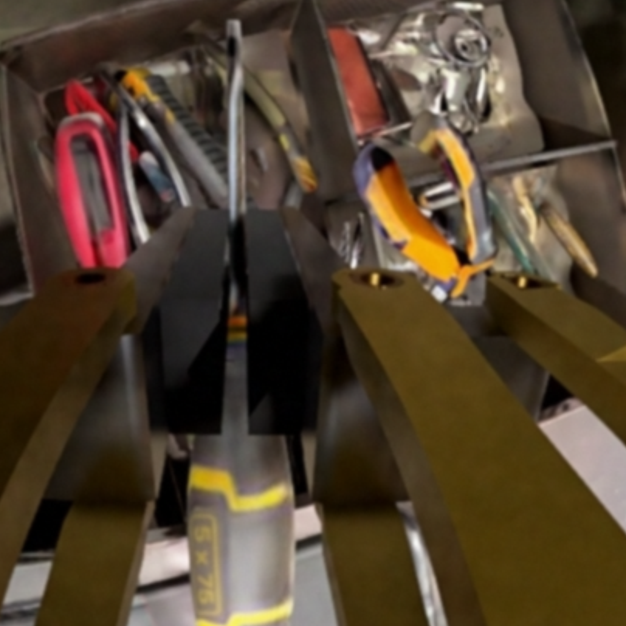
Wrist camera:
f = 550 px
Where is the orange pliers at (x=386, y=208) left-right relative to the gripper fingers, and how far? [cm] Return JSON. Use signs: + is left. -> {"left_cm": -6}
From this vantage point, how far off is the orange pliers at (x=386, y=208)? [cm] Return JSON. -> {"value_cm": 22}
